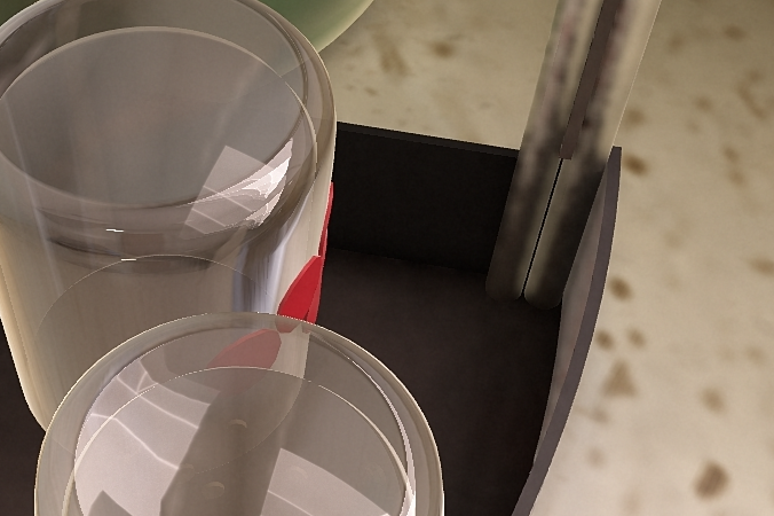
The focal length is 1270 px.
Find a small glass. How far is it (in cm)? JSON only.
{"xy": [265, 453], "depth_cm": 14.3}
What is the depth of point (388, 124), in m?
0.28
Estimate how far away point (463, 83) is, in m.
0.29
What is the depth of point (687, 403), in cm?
23.4
